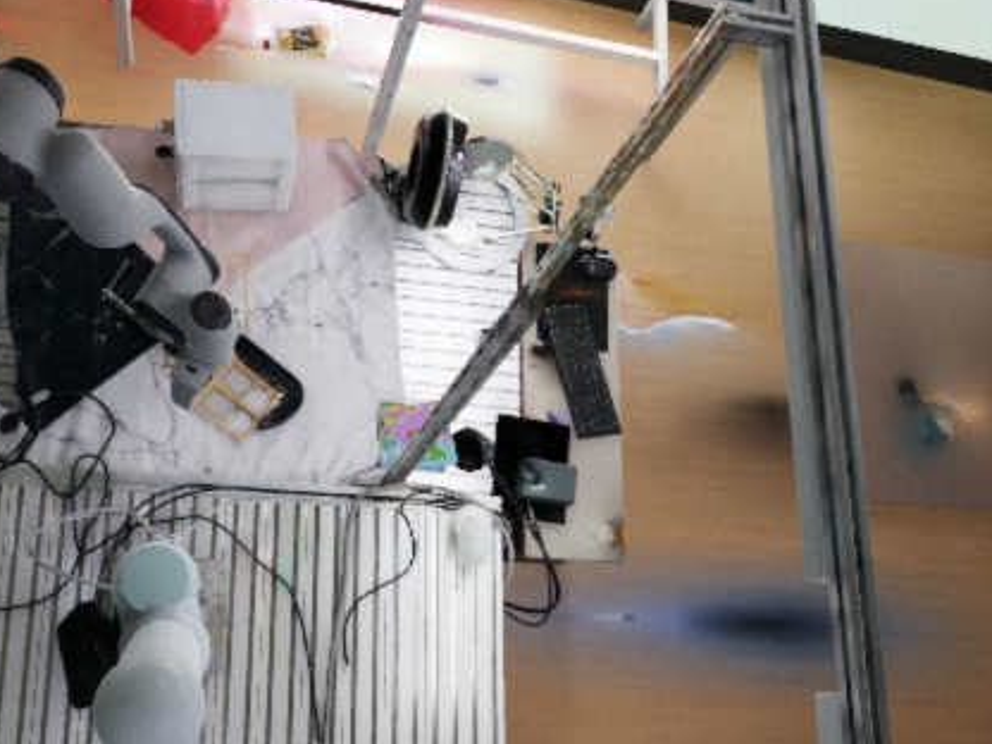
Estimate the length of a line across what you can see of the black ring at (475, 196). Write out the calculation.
Real size ≈ 31.8 cm
Endpoints: (438, 263), (507, 140)
Size in pixels = √((507 - 438)² + (263 - 140)²) = 141 px
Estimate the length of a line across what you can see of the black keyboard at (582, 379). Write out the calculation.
Real size ≈ 30.8 cm
Endpoints: (561, 308), (600, 436)
Size in pixels = √((600 - 561)² + (436 - 308)²) = 134 px
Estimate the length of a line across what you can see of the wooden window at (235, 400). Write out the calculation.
Real size ≈ 13.4 cm
Endpoints: (216, 424), (257, 375)
Size in pixels = √((257 - 216)² + (424 - 375)²) = 64 px
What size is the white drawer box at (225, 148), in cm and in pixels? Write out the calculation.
Real size ≈ 26.2 cm
Endpoints: (224, 209), (228, 81)
Size in pixels = √((228 - 224)² + (209 - 81)²) = 128 px
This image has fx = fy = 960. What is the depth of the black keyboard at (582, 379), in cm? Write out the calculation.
Depth = focal length × real size / size in pixels = 960 × 30.8 / 134 = 220.7 cm
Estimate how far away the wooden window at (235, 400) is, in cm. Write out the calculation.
Depth = focal length × real size / size in pixels = 960 × 13.4 / 64 = 201.0 cm
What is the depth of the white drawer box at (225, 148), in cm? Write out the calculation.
Depth = focal length × real size / size in pixels = 960 × 26.2 / 128 = 196.5 cm
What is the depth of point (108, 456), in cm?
192.5
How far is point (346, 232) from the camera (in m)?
2.144
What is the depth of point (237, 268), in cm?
207.2
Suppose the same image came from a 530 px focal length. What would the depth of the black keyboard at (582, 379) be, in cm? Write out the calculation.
Depth = focal length × real size / size in pixels = 530 × 30.8 / 134 = 121.8 cm
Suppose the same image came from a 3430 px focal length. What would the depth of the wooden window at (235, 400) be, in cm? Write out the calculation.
Depth = focal length × real size / size in pixels = 3430 × 13.4 / 64 = 718.2 cm
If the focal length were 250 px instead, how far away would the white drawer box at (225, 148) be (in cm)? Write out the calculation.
Depth = focal length × real size / size in pixels = 250 × 26.2 / 128 = 51.2 cm
